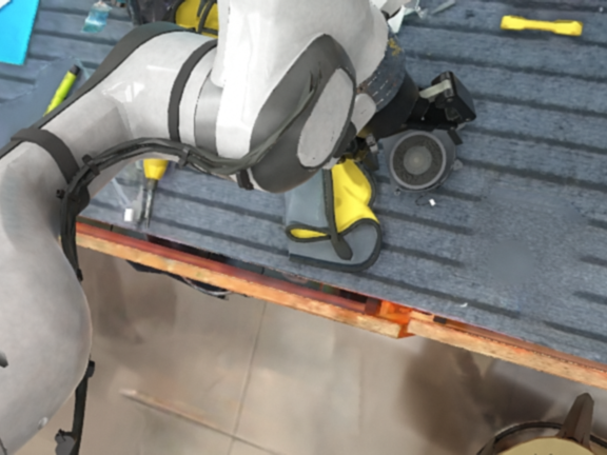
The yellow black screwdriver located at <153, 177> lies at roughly 85 centimeters from the camera.
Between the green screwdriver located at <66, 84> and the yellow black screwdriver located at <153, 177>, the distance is 21 centimeters.
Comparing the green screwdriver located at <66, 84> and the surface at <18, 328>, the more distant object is the green screwdriver located at <66, 84>.
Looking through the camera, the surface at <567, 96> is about 68 centimeters away.
